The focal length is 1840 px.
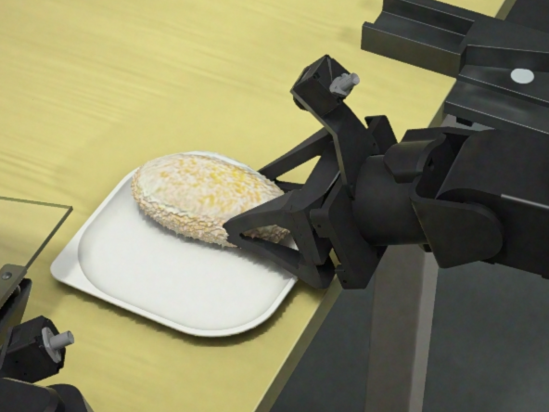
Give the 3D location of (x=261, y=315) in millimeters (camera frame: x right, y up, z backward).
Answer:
(-8, -69, -1156)

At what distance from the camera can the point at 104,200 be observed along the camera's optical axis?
1.23m

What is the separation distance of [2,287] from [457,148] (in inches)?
11.51

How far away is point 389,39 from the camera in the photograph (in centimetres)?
135.0

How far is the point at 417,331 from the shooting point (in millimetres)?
1797

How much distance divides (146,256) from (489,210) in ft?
0.80

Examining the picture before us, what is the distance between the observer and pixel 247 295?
3.874ft

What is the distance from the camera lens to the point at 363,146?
114.4 centimetres

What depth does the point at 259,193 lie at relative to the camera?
3.912ft

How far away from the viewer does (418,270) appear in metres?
1.74

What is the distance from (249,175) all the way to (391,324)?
2.061ft

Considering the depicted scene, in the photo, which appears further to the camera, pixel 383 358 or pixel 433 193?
pixel 383 358

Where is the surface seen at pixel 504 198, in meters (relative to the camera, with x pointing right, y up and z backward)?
(0.135, 0.005, -1.074)

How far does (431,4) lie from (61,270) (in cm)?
37.2

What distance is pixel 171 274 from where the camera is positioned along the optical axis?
1.19 metres

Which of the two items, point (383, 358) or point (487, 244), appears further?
point (383, 358)

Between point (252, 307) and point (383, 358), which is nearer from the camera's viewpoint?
point (252, 307)

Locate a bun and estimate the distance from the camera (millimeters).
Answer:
(183, 179), 1197 millimeters
